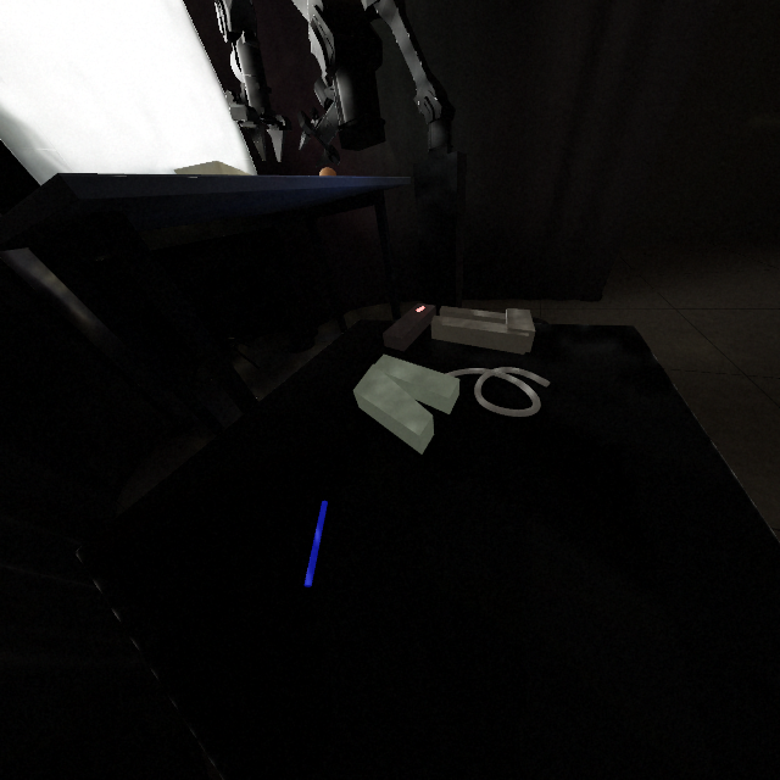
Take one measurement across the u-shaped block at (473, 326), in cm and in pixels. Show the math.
True size ≈ 18.4 cm
Edge pixels: (431, 323), (534, 332)
Size in the image = √((534 - 431)² + (332 - 323)²) = 103 px
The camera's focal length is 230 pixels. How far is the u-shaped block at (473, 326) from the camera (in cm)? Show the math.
Depth = focal length · true size / size in the image = 230 · 18.4 / 103 = 41.1 cm
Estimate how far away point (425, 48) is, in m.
1.10
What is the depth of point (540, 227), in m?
1.30
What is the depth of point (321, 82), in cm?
81.7
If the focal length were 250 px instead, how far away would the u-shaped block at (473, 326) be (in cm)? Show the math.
Depth = focal length · true size / size in the image = 250 · 18.4 / 103 = 44.7 cm
